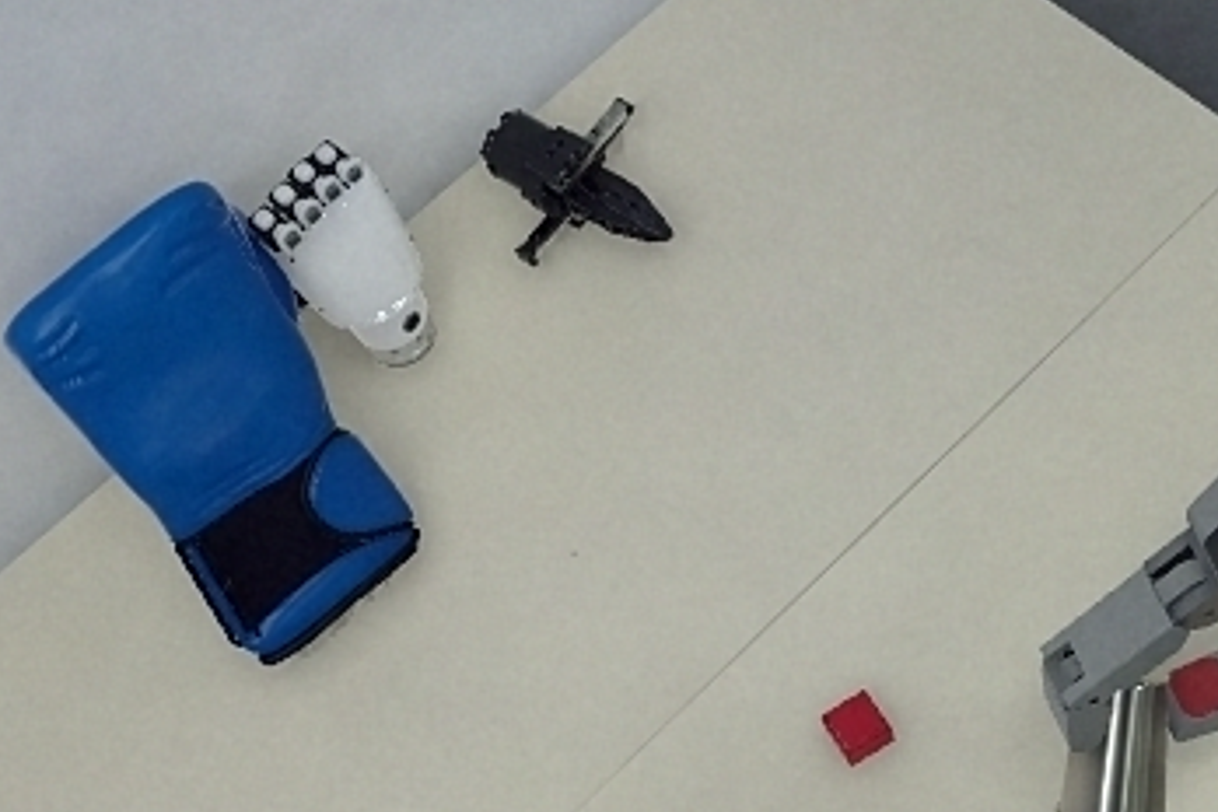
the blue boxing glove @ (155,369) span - 0.3 m
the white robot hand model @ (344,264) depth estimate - 1.3 m
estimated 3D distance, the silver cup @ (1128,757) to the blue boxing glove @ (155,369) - 0.6 m
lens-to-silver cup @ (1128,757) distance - 1.1 m
